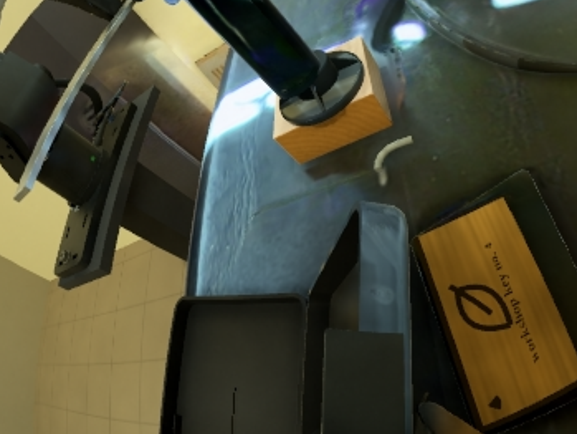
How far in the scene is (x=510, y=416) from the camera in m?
0.09

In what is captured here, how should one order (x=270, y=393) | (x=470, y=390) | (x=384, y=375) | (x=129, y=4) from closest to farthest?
1. (x=384, y=375)
2. (x=470, y=390)
3. (x=270, y=393)
4. (x=129, y=4)

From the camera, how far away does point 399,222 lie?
75 mm

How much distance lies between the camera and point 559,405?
0.09 meters

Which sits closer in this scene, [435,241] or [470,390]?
[470,390]

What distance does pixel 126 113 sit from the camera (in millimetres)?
388

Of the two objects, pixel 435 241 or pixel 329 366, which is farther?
pixel 435 241

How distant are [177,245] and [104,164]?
0.14m

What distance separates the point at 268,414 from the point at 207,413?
0.129 feet

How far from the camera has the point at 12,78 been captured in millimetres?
256

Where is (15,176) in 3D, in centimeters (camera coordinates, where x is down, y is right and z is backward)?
(-2.5, -26.1, -29.6)

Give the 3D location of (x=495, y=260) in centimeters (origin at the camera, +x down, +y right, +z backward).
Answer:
(1.7, 6.9, -11.4)

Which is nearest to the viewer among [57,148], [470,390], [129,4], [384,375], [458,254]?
[384,375]

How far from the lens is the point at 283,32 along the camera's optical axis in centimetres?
14.9

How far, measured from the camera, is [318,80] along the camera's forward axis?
6.67 inches

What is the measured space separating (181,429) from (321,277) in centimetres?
12.7

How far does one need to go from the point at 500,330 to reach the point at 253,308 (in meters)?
0.12

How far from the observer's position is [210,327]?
195 millimetres

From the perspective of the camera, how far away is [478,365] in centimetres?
10.4

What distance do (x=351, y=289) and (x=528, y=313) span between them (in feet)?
0.19

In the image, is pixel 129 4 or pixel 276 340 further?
pixel 129 4

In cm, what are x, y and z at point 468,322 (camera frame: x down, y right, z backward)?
(3.6, 5.7, -11.1)
